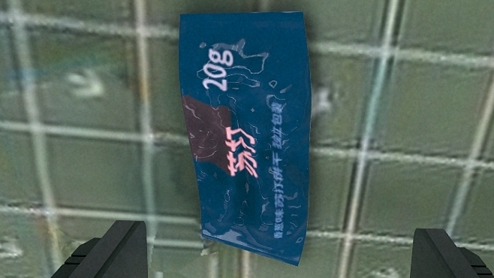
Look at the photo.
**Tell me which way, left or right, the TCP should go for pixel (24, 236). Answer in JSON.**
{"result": "left"}

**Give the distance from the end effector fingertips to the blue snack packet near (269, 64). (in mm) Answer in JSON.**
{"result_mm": 92}

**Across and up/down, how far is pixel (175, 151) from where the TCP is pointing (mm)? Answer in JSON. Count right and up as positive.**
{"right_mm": -50, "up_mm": 2}

